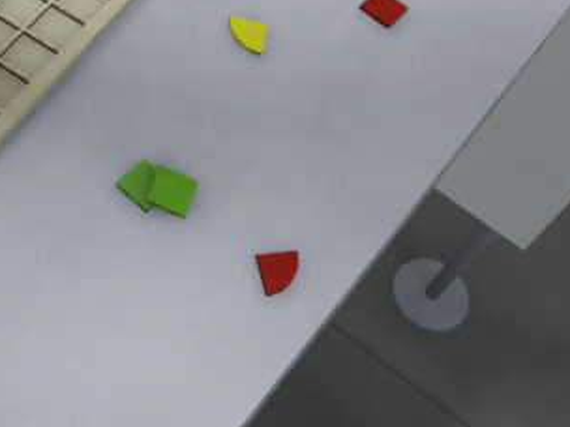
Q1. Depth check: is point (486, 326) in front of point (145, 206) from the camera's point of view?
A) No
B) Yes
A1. A)

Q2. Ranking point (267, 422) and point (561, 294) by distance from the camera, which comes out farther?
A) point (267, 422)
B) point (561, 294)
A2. B)

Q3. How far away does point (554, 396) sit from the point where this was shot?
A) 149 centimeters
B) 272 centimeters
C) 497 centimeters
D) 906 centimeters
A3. A)

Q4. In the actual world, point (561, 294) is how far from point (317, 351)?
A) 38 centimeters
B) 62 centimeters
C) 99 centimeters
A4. A)

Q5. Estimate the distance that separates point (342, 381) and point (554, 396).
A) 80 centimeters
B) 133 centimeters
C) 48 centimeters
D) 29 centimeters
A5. D)

